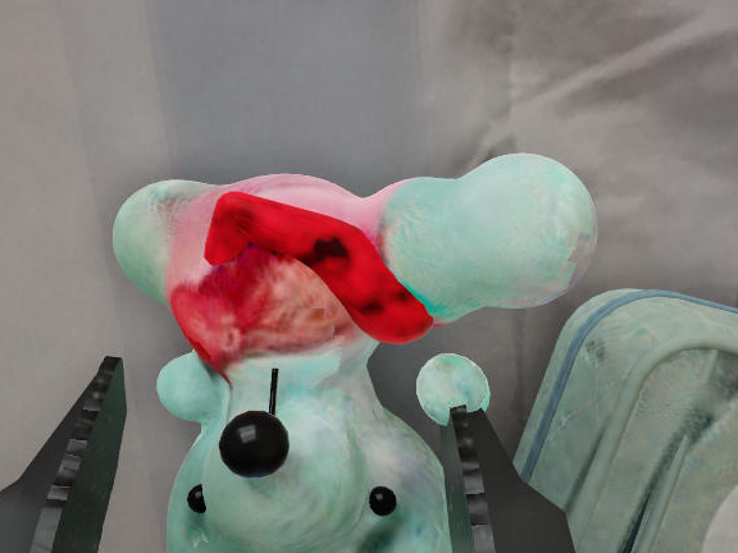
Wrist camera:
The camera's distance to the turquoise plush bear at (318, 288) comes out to 11.0 centimetres.
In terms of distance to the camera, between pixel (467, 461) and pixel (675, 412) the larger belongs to pixel (675, 412).
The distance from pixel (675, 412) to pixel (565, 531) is 4.9 centimetres.
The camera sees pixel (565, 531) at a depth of 9.7 centimetres.
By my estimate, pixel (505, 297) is 11.2 centimetres from the camera.
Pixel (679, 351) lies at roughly 13.1 centimetres from the camera.
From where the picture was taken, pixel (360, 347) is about 12.0 centimetres away.
